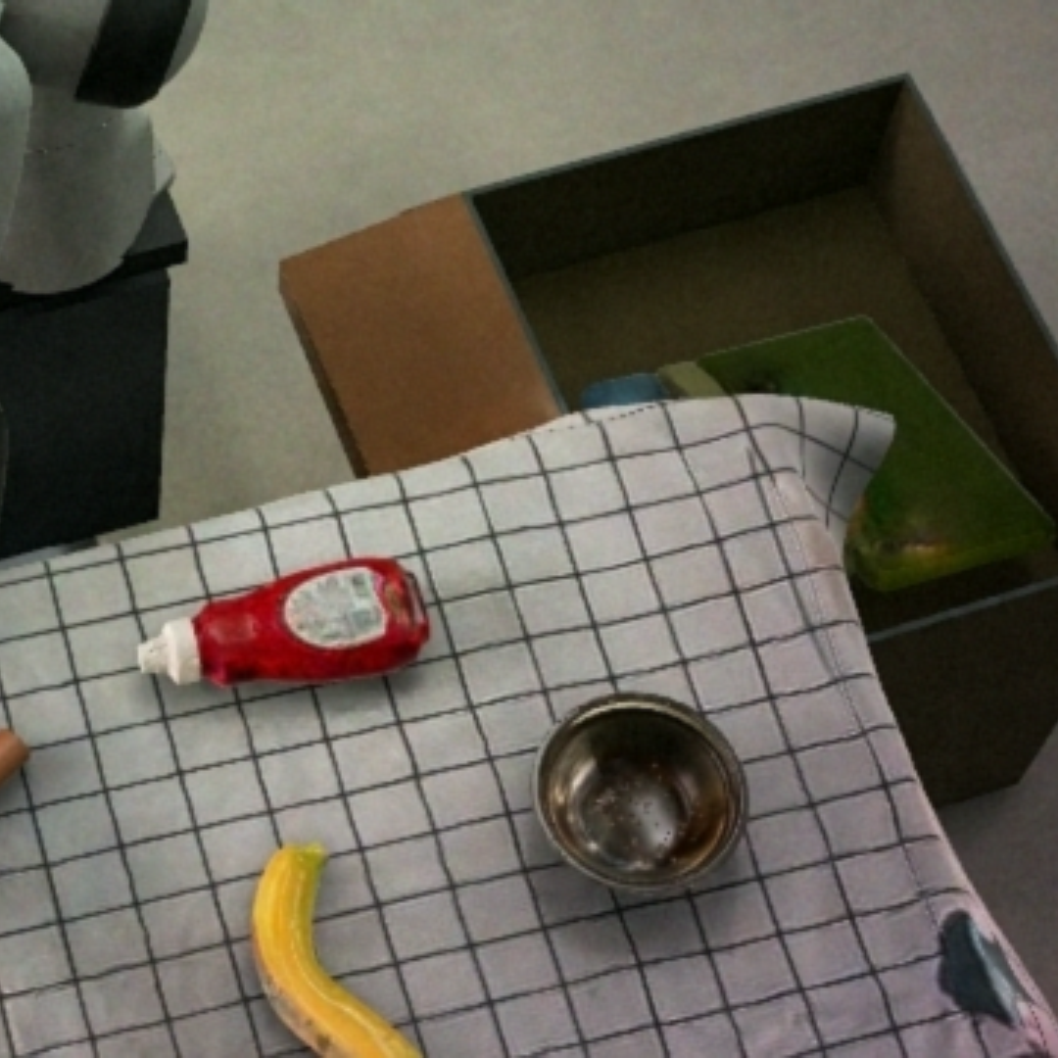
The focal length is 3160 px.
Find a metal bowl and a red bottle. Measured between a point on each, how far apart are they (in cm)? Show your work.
Metal bowl: at (595, 789), depth ≈ 195.8 cm
Red bottle: at (342, 615), depth ≈ 195.5 cm
Difference in the image plane ≈ 19.0 cm
Depth difference = 195.8 - 195.5 = 0.3 cm
Total distance = √(difference in the image plane² + depth difference²) = √(19.0² + 0.3²) = 19.0 cm
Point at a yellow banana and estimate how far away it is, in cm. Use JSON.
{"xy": [307, 991], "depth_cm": 186.2}
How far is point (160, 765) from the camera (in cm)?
195.4
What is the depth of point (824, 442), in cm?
212.8
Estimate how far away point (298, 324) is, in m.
2.552
